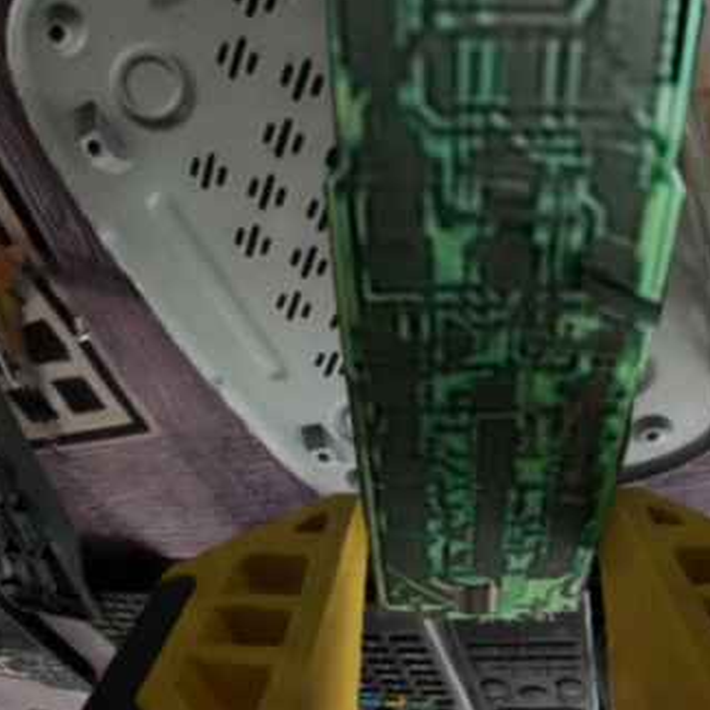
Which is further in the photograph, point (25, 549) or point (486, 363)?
point (25, 549)

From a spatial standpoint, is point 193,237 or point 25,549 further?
point 25,549

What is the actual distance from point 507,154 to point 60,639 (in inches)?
13.86

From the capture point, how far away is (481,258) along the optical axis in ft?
0.284

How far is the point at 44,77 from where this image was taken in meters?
0.135

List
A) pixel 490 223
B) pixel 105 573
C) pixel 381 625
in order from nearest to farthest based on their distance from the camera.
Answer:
pixel 490 223
pixel 381 625
pixel 105 573

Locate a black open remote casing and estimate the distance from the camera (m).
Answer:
(40,564), 0.247 m

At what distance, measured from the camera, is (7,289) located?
7.22 inches

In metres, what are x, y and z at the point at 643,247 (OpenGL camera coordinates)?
(0.035, 0.014, -0.082)

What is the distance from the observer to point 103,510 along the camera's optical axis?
24.6cm

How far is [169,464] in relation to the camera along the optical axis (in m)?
0.219

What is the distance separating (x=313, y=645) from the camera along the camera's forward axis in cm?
8.2

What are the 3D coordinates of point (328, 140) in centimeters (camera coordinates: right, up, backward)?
(-0.6, 4.1, -13.5)

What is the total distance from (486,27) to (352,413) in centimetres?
5.8

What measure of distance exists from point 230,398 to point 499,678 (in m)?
0.144

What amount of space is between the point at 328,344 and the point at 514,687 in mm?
157

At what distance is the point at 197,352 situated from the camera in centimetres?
17.7

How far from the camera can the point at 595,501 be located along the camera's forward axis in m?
0.114

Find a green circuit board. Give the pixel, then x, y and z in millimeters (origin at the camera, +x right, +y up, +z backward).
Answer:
[555,38], at (20, 33, -68)
